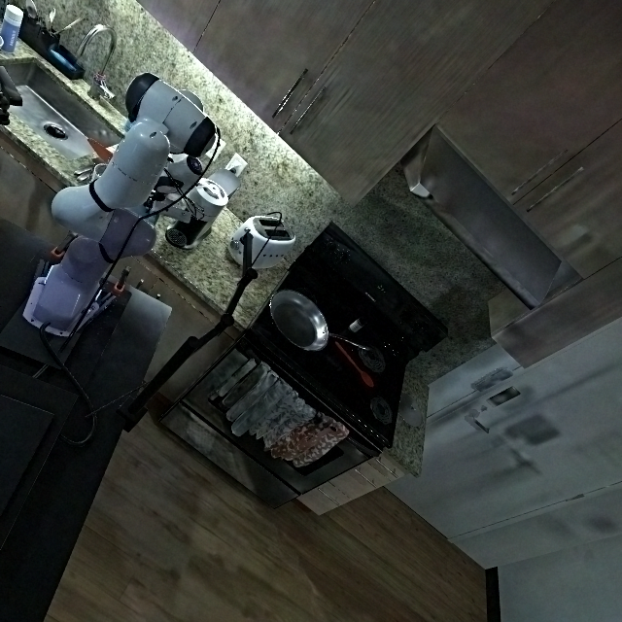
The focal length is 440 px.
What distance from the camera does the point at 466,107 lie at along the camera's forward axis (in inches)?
57.53

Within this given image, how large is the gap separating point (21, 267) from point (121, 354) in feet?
1.289

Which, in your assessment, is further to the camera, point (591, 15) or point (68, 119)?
point (68, 119)

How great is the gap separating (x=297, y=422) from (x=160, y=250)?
0.898 m

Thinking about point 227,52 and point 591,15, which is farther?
point 227,52

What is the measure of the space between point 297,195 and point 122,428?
4.299ft

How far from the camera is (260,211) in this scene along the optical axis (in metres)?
2.210

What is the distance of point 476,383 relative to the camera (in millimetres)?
2392

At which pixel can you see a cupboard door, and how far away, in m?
[356, 94], 1.533 m

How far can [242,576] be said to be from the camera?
2138 millimetres

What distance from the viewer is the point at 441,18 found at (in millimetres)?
1355

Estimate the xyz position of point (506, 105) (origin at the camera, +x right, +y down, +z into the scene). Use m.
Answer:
(0.630, -0.661, 1.427)

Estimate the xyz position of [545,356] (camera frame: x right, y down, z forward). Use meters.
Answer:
(0.983, 0.189, 1.859)

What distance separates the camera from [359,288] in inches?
85.80

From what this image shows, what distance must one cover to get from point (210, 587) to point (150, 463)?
2.064 feet

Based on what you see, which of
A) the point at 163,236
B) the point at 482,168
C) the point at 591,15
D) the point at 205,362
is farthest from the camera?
the point at 205,362

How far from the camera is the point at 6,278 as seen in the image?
1.299 m

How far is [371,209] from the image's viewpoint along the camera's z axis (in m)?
2.046

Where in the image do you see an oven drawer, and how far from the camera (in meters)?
(183, 413), 2.173 meters

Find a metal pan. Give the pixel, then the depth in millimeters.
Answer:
[309,335], 1959 millimeters
